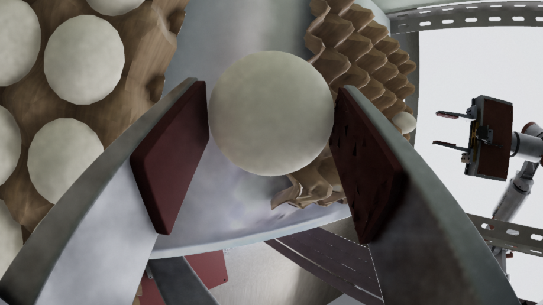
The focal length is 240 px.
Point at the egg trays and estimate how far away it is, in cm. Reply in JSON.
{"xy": [157, 86], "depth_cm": 13.9}
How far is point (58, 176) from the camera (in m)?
0.068
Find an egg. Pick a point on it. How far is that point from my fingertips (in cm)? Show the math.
Where the fingertips would meet: pixel (269, 113), depth ≈ 7.8 cm
Egg: pixel (282, 116), depth ≈ 5.9 cm
Forward = object depth − fingertip depth = 5.9 − 7.8 = -1.9 cm
Right of the fingertips ≈ 0.3 cm
Down from the fingertips ≈ 0.3 cm
Total distance = √(forward² + right² + down²) = √((-1.9)² + 0.3² + 0.3²) = 1.9 cm
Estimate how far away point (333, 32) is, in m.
0.267
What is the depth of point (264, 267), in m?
1.637
